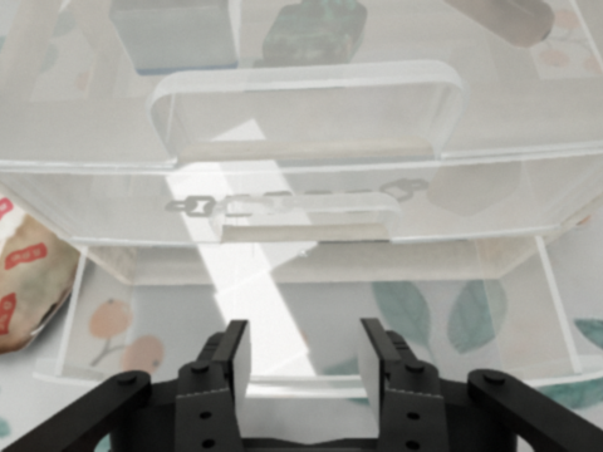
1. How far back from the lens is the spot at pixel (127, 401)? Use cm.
9.6 cm
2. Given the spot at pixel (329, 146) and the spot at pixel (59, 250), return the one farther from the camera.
The spot at pixel (59, 250)
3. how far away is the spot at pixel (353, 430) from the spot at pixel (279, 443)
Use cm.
12.8 cm
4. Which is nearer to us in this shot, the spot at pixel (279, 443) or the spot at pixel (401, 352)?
The spot at pixel (279, 443)
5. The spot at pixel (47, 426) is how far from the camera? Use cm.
8.5 cm
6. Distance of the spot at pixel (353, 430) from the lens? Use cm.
19.6 cm
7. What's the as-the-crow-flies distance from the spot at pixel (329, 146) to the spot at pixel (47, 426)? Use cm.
9.6 cm
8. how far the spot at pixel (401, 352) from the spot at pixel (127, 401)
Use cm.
8.2 cm
